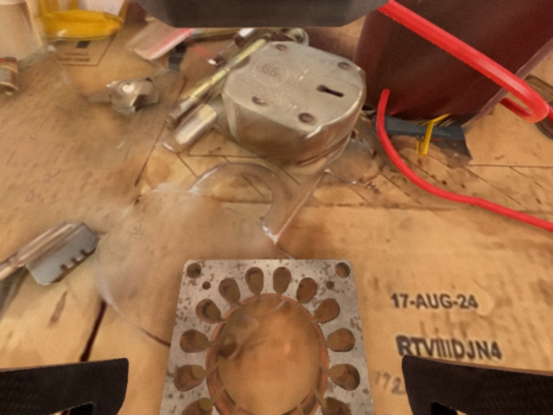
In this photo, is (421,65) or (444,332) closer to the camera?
(444,332)

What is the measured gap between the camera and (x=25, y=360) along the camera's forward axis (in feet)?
0.328

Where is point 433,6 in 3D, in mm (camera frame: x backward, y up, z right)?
(-110, 96, 75)

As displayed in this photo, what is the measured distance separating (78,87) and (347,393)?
0.251 m

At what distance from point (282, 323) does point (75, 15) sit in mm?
282

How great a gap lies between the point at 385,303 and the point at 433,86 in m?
0.126

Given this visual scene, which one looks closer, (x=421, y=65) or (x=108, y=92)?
(x=421, y=65)

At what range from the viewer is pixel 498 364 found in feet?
0.327

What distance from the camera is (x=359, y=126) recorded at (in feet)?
0.518

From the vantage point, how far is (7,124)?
157 mm

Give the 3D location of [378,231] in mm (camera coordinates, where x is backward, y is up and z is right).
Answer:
(-126, -13, 55)

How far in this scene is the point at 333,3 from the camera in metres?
0.023

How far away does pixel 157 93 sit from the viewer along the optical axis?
168mm

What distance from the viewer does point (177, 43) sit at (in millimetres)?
188

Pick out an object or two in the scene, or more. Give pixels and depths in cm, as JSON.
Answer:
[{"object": "large silver key", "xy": [56, 253], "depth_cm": 11.6}, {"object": "silver padlock", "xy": [288, 108], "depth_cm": 11.6}, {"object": "small plastic bag", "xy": [162, 40], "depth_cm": 18.8}, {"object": "red cable", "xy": [398, 163], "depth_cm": 13.1}, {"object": "small metal fitting", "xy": [139, 89], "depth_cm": 15.5}]

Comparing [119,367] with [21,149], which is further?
[21,149]

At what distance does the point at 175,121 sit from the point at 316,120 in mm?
95

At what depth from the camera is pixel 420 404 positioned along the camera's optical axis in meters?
0.069
